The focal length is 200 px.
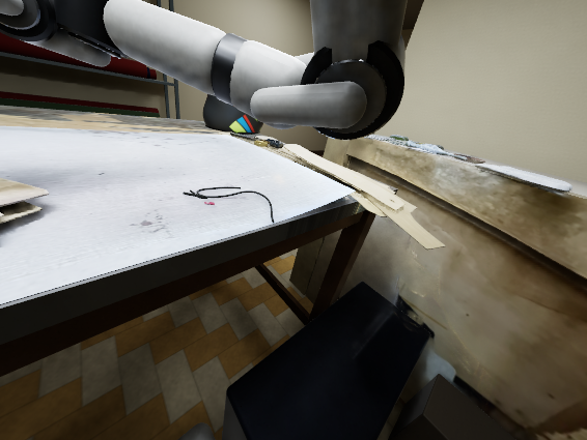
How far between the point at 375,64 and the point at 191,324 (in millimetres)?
1247

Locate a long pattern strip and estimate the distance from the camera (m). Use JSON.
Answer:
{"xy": [328, 166], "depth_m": 0.546}

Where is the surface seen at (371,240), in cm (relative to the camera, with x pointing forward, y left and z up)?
(92.5, -33.2, -8.3)

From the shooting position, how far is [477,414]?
0.754 meters

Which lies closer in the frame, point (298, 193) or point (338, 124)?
point (338, 124)

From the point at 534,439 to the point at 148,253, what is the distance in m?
1.165

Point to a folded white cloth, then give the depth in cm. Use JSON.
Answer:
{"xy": [487, 167], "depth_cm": 58.1}

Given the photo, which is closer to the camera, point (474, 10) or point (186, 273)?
point (186, 273)

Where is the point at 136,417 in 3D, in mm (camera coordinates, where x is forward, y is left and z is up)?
(729, 572, -703)

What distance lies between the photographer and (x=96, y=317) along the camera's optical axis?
0.216m

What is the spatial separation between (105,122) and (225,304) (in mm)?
1005

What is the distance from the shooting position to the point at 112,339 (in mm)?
899

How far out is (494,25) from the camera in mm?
816

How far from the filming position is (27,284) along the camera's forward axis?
14.8 centimetres

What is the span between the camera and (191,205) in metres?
0.292

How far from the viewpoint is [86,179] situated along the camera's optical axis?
0.291 metres

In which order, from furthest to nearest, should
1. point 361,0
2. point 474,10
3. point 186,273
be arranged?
point 474,10, point 186,273, point 361,0

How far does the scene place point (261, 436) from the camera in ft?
1.500

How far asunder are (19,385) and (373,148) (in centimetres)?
158.3
